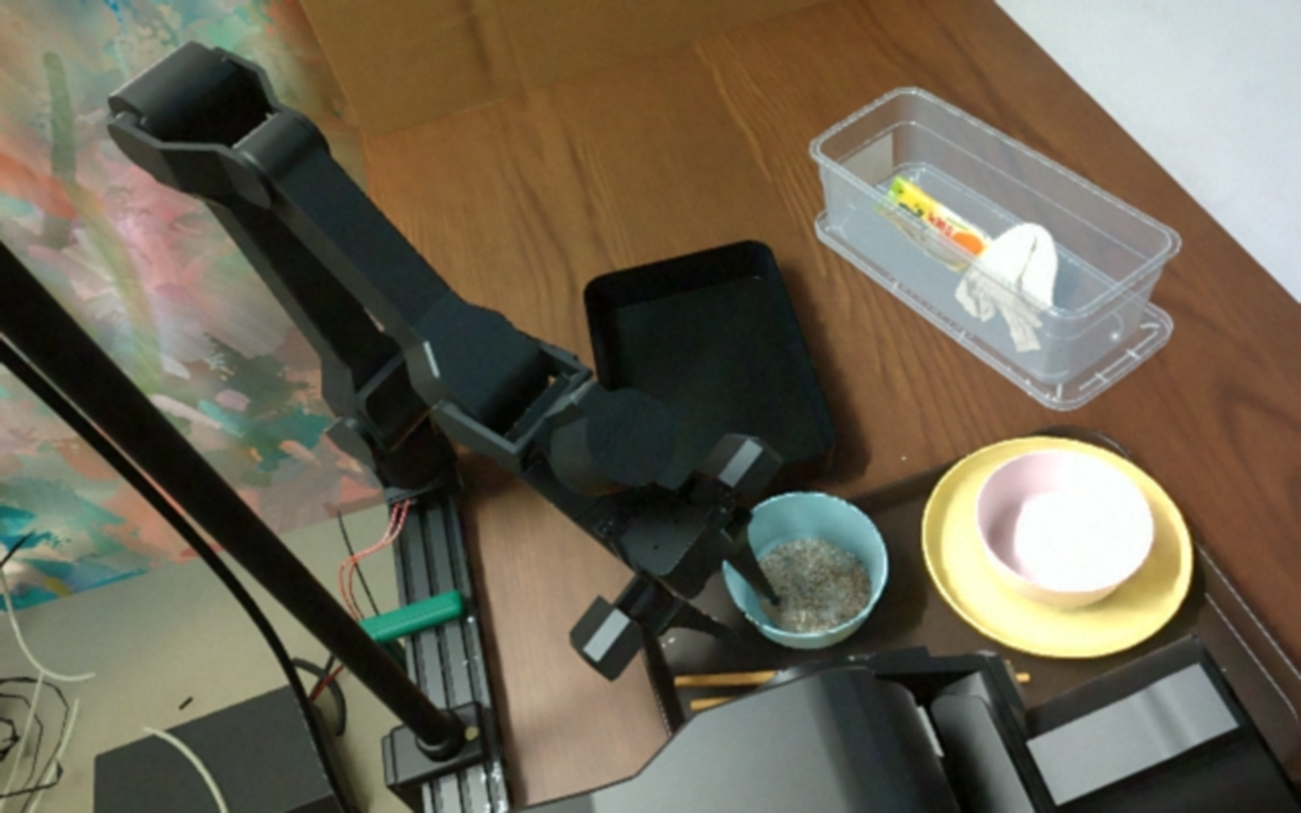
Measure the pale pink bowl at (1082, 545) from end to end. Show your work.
Physical span ≈ 12.0 cm
Opposite edges: (1001, 465), (1119, 584)
Span in pixels = √((1119 − 1001)² + (584 − 465)²) = 168 px
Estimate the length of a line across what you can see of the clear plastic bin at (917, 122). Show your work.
Physical span ≈ 33.3 cm
Opposite edges: (815, 138), (1140, 325)
Span in pixels = √((1140 − 815)² + (325 − 138)²) = 375 px
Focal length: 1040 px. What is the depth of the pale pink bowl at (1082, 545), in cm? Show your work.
Distance from the camera = focal length × physical span / span in pixels = 1040 × 12.0 / 168 = 74.3 cm
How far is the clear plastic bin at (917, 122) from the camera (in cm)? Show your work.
Distance from the camera = focal length × physical span / span in pixels = 1040 × 33.3 / 375 = 92.4 cm
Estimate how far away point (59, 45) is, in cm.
117.5
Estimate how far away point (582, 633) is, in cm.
68.9
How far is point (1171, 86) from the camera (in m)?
0.967
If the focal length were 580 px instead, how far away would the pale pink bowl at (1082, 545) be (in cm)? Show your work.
Distance from the camera = focal length × physical span / span in pixels = 580 × 12.0 / 168 = 41.4 cm
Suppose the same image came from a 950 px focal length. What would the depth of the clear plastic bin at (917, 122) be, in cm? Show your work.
Distance from the camera = focal length × physical span / span in pixels = 950 × 33.3 / 375 = 84.4 cm
